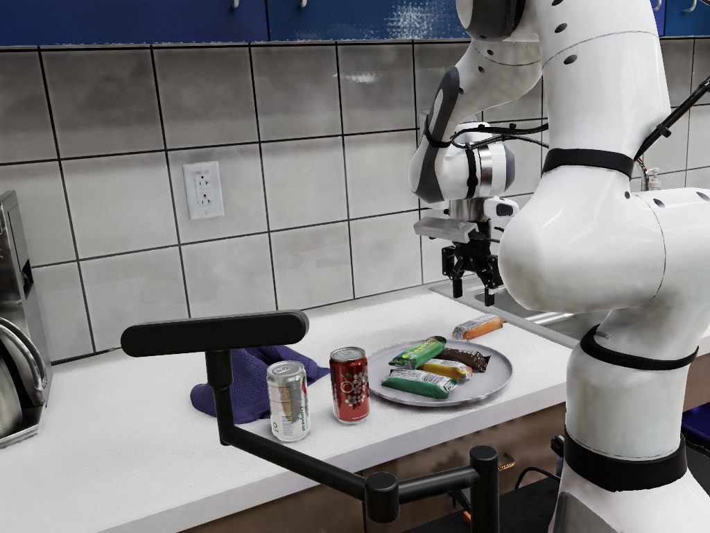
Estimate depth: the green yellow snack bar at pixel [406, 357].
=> 102.5 centimeters
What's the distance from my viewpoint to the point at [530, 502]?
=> 81.7 centimeters
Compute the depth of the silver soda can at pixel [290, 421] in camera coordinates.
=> 86.7 centimeters
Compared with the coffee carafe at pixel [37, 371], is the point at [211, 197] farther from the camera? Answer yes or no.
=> yes
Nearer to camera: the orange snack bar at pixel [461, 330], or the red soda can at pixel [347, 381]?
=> the red soda can
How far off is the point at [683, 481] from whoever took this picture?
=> 59.8 centimeters
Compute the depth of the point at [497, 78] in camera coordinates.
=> 84.5 centimeters
